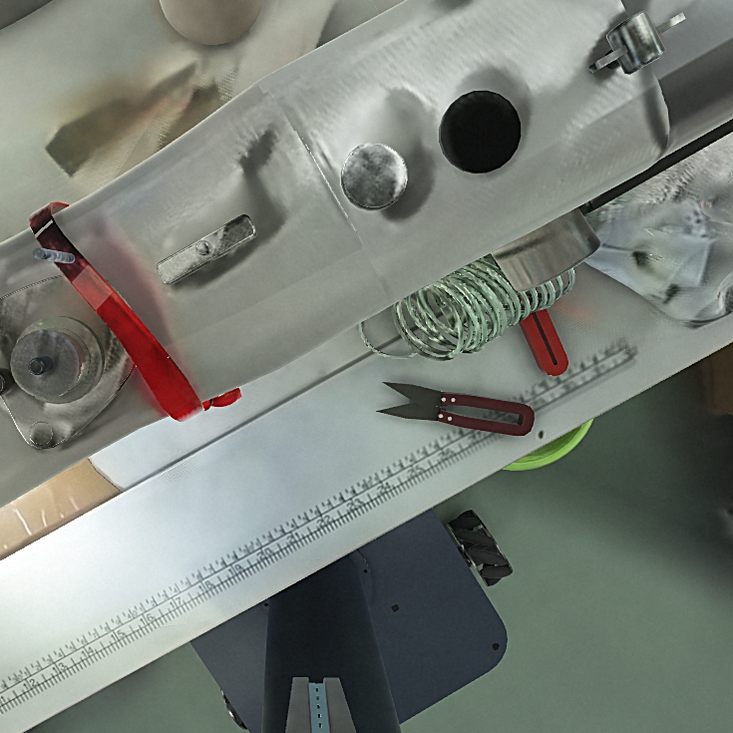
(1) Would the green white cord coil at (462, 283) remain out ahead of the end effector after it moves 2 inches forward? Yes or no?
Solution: Yes.
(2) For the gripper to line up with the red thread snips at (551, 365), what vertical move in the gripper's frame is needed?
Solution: 4.5 inches up.
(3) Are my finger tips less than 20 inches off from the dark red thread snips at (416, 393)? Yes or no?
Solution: Yes.
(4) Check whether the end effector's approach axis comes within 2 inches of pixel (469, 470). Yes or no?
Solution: No.
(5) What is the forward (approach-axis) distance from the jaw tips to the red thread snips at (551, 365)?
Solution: ~8.4 inches.
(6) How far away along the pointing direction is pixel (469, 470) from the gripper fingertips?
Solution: ~9.2 inches.
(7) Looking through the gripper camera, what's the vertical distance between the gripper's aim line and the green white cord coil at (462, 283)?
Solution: 6.3 inches up.
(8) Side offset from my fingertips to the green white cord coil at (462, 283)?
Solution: 3.6 inches to the right.
